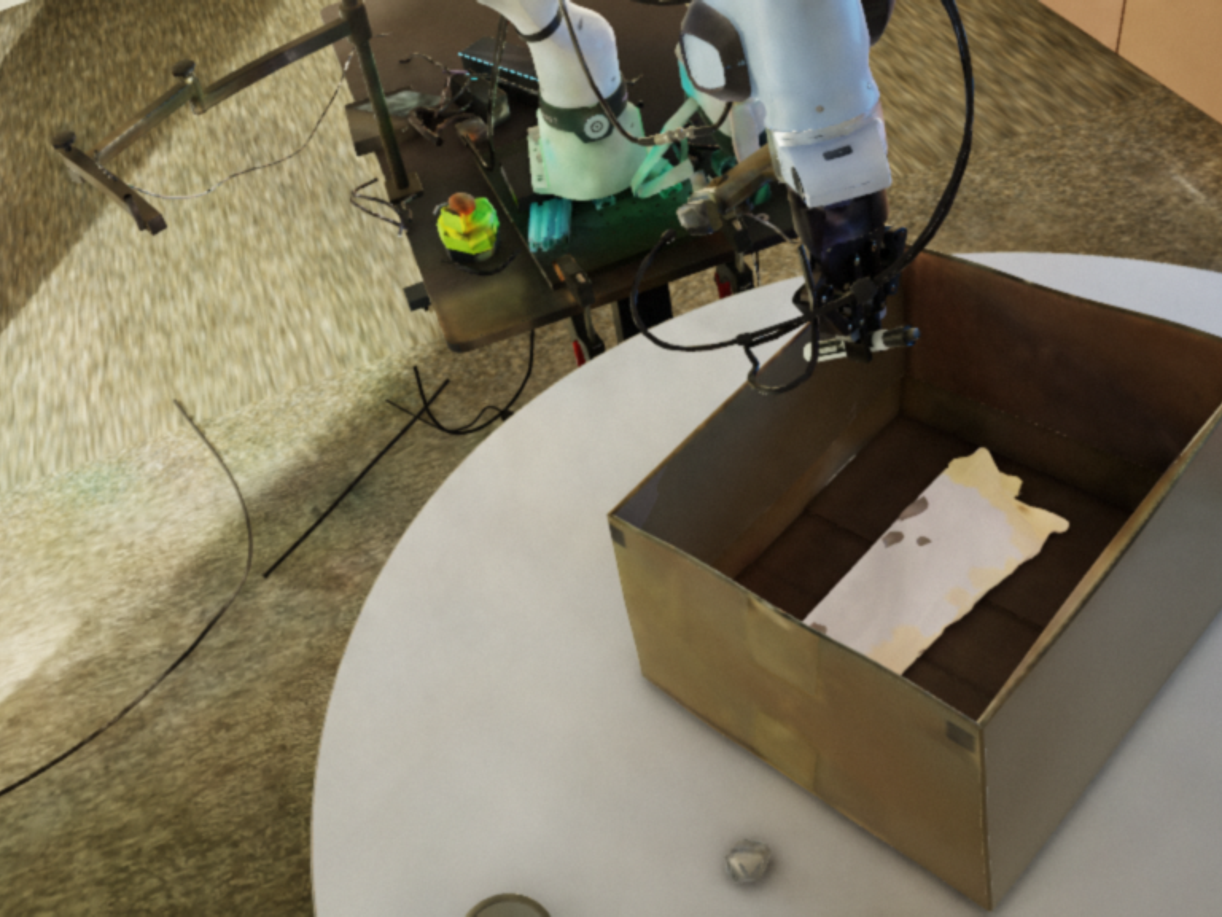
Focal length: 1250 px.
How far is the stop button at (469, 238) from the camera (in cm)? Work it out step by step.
Actual size ≈ 10.0 cm
Endpoints: (469, 194), (469, 262)
Size in the image = 262 - 194 = 68 px
Distance = focal length × actual size / size in the image = 1250 × 10.0 / 68 = 183.8 cm
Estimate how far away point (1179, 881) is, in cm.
104.8
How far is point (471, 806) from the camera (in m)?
1.25
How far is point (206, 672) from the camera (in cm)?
239.2
